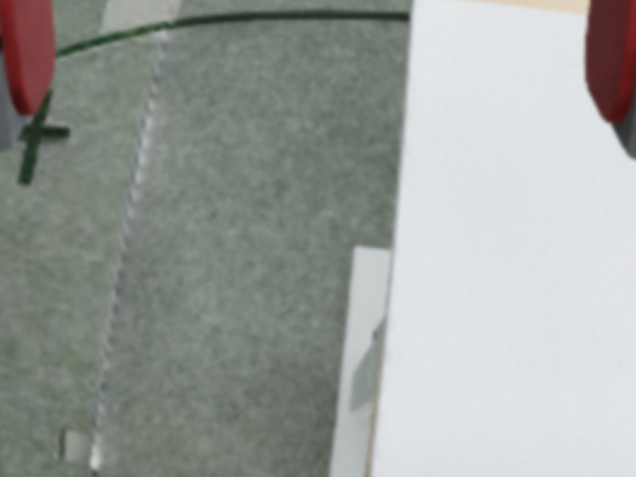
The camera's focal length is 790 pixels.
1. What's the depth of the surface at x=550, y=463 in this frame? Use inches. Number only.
12.9
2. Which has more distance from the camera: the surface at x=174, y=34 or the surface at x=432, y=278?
surface at x=174, y=34
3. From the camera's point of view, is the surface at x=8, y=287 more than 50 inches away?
Nope
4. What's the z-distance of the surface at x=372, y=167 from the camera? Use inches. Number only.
41.1
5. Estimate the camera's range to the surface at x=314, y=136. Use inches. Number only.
41.5
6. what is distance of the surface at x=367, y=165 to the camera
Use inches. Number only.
41.2
